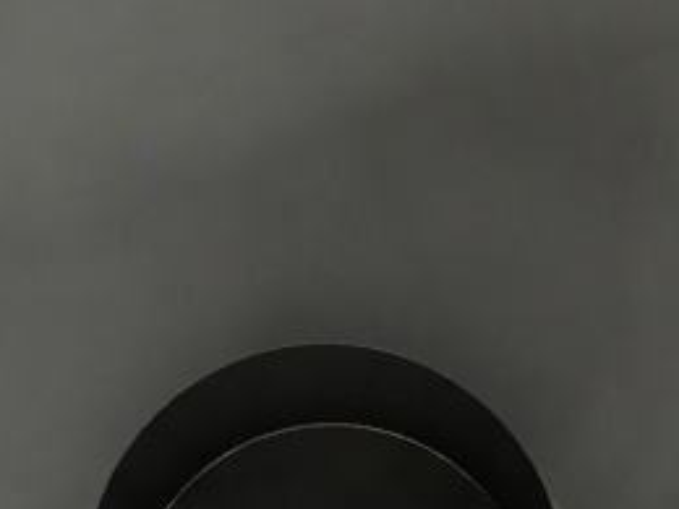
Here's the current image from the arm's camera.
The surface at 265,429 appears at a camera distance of 0.16 m.
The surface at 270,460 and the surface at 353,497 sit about 0.01 m from each other.
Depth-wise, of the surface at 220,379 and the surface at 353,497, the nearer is the surface at 353,497.
